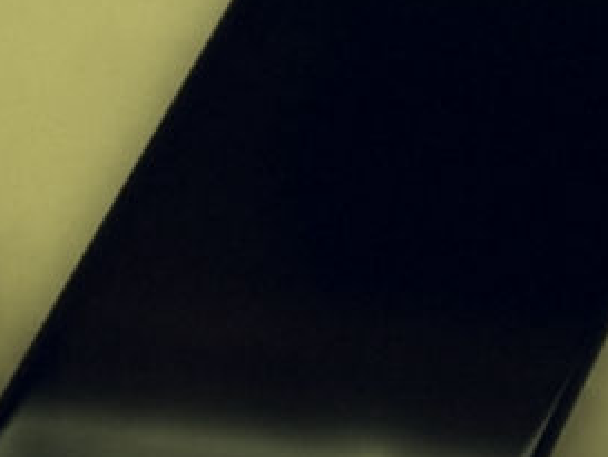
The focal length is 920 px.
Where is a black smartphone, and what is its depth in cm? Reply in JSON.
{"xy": [413, 94], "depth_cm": 14.1}
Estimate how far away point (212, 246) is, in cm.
13.7
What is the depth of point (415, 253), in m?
0.136
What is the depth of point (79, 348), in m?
0.135
